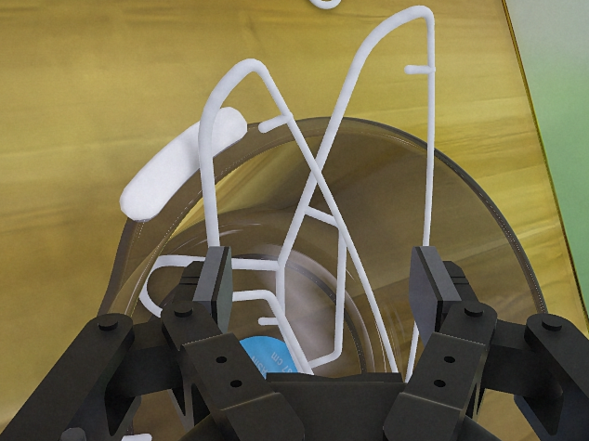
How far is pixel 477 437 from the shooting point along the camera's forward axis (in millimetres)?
124

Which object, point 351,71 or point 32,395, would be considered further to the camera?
point 351,71

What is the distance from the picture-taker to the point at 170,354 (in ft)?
0.529

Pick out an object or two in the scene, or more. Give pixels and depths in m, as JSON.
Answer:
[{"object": "hanger", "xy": [348, 84], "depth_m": 0.373}]

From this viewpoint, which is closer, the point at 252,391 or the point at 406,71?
the point at 252,391

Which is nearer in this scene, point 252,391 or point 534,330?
point 252,391

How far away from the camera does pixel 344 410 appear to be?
131 millimetres

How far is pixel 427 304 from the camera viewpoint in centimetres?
18.4

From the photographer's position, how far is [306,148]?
329mm

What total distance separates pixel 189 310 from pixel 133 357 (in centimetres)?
1.8

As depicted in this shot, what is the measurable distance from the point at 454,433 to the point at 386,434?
1.3 centimetres

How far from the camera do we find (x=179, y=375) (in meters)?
0.165

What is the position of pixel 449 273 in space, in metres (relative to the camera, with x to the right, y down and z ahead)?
(0.048, 0.016, 0.194)

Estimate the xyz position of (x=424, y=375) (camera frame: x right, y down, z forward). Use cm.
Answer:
(2.7, 3.3, 13.2)

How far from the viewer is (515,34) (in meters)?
0.803

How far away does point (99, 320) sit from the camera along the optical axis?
0.518 ft

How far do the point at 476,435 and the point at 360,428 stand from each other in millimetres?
23

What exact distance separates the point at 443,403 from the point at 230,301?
0.097m
